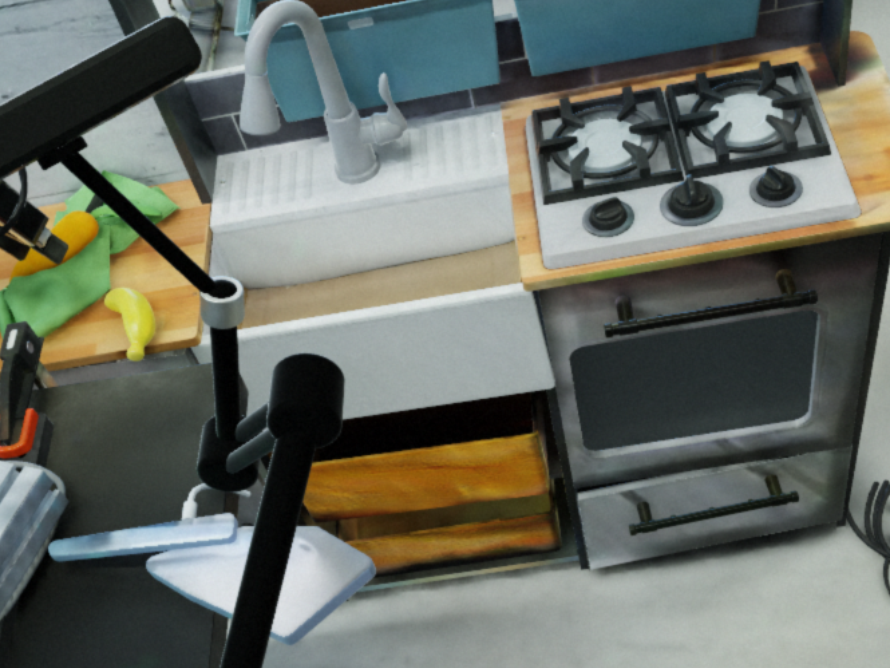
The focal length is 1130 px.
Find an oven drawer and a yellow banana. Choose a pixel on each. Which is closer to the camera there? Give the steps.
Oven drawer: at (655, 522), depth ≈ 136.9 cm
Yellow banana: at (131, 311), depth ≈ 109.9 cm
Depths: 109.9 < 136.9
Answer: yellow banana
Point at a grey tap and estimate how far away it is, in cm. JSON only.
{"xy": [262, 30], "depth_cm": 101.9}
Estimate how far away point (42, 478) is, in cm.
74.6
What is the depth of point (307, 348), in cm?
113.5
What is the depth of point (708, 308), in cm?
109.5
